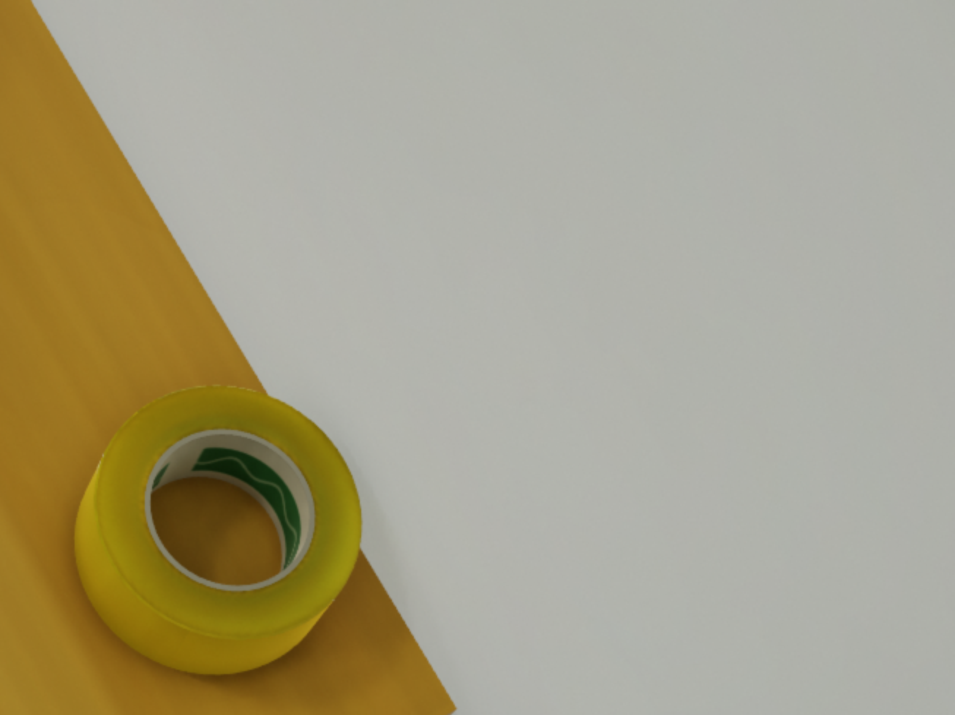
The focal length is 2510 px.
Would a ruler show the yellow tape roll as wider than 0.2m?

No

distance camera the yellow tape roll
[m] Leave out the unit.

1.193

